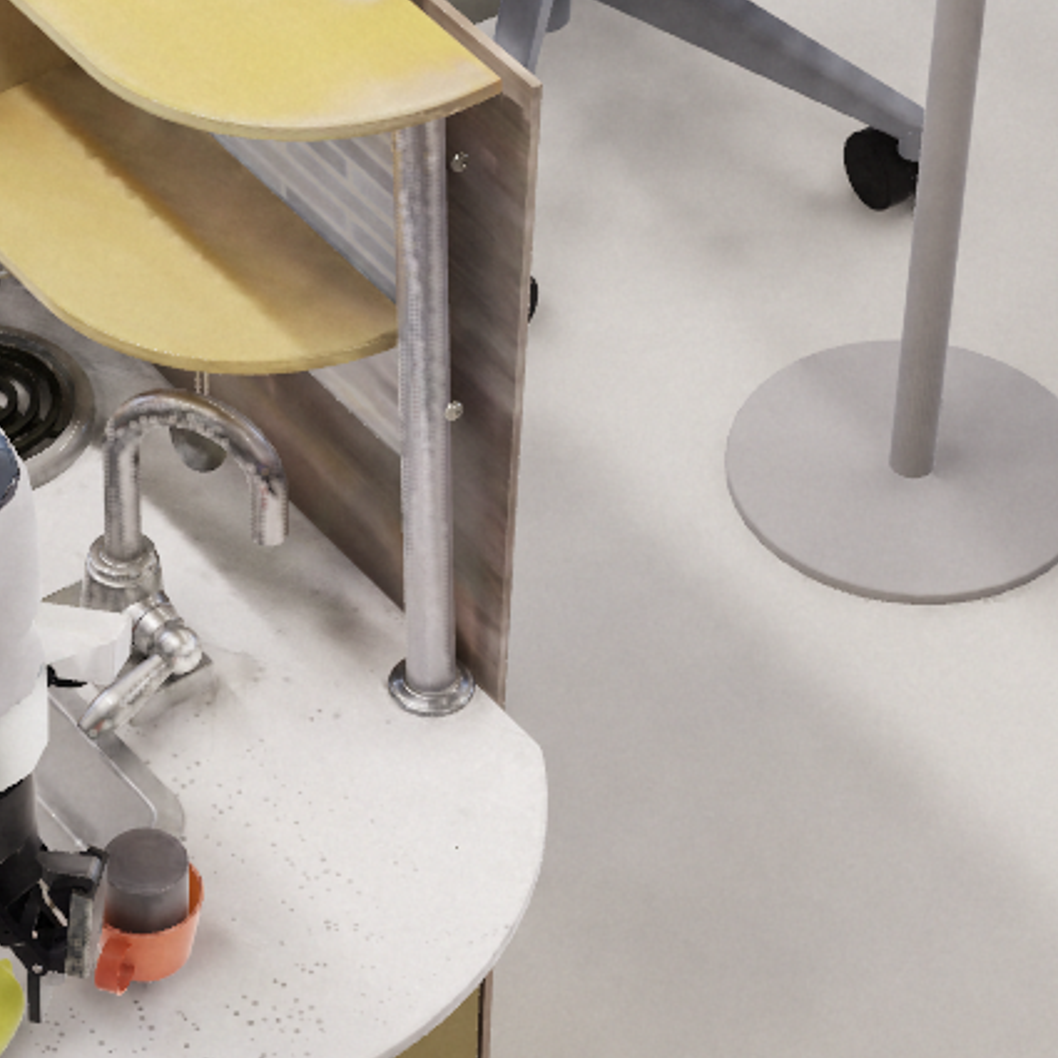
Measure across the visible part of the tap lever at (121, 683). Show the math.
Actual size ≈ 7.3 cm
Endpoints: (77, 723), (186, 626)
Size in pixels = √((186 − 77)² + (723 − 626)²) = 146 px
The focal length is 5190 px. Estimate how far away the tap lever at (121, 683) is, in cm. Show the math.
Distance from the camera = focal length × actual size ÷ size in pixels = 5190 × 7.3 ÷ 146 = 259.5 cm
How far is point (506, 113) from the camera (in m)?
2.424
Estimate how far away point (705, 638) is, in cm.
349.1
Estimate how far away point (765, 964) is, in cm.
327.1
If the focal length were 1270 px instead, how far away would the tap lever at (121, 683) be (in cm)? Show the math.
Distance from the camera = focal length × actual size ÷ size in pixels = 1270 × 7.3 ÷ 146 = 63.5 cm
